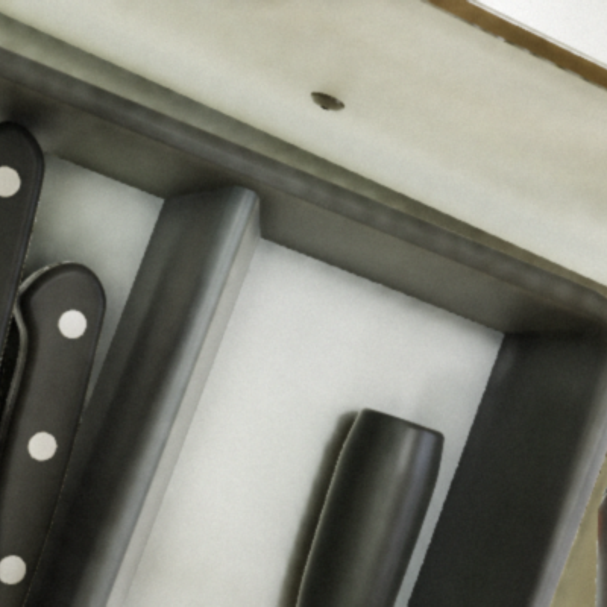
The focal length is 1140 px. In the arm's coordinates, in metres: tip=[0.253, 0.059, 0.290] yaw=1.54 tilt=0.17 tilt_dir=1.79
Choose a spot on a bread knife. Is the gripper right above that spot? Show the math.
Bread knife: pixel (55, 325)
Going straight down, the gripper lands at: (86, 373)
Error right in the image ≈ -0.009 m
Error up in the image ≈ 0.016 m
Image right, in the arm's axes = (cos(yaw), sin(yaw)) = (cos(1.54), sin(1.54)) = (0.031, 1.000)
Image up, in the arm's axes = (-sin(yaw), cos(yaw)) = (-1.000, 0.031)
Move = error right × image right + error up × image up = -0.009 × (0.031, 1.000) + 0.016 × (-1.000, 0.031) = (-0.016, -0.009) m
Goal = tip + move = (0.253, 0.059) + (-0.016, -0.009) = (0.237, 0.050) m
Distance to move = √((-0.016)² + (-0.009)²) = 0.018 m
Lined up (within 0.02 m)? 0.018 < 0.02, so yes
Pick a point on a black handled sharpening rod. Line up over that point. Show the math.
Black handled sharpening rod: pixel (363, 516)
Going straight down, the gripper lands at: (86, 373)
Error right in the image ≈ 0.073 m
Error up in the image ≈ -0.038 m
Image right, in the arm's axes = (cos(yaw), sin(yaw)) = (cos(1.54), sin(1.54)) = (0.031, 1.000)
Image up, in the arm's axes = (-sin(yaw), cos(yaw)) = (-1.000, 0.031)
Move = error right × image right + error up × image up = 0.073 × (0.031, 1.000) + (-0.038) × (-1.000, 0.031) = (0.040, 0.072) m
Goal = tip + move = (0.253, 0.059) + (0.040, 0.072) = (0.293, 0.131) m
Distance to move = √(0.040² + 0.072²) = 0.082 m
Lined up before moving (within 0.02 m)? 0.082 ≥ 0.02, so no
